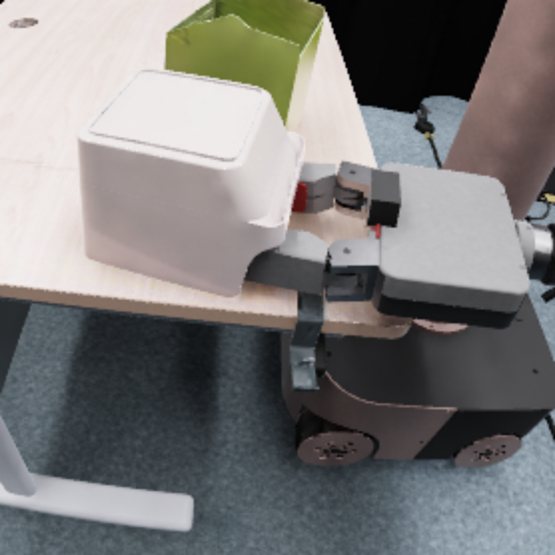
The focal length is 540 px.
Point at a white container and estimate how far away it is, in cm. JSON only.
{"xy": [198, 164], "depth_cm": 33.3}
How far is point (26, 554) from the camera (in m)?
0.777
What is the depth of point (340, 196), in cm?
44.9
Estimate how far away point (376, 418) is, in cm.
81.4
